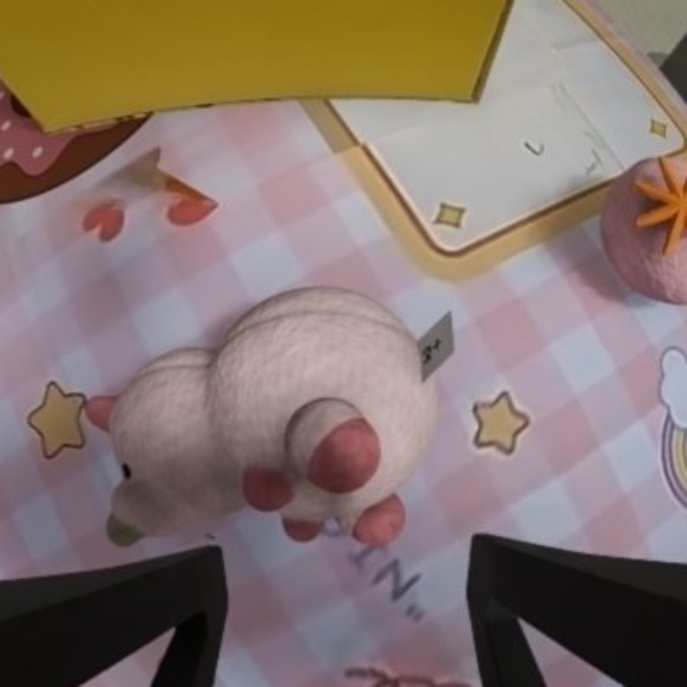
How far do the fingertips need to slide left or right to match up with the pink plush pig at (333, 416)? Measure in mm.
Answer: left: 4
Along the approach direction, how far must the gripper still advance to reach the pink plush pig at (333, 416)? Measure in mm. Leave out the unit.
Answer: 36
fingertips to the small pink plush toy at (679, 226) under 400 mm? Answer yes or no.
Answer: Yes.
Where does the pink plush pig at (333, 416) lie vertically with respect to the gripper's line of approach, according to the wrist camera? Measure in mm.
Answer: up: 23
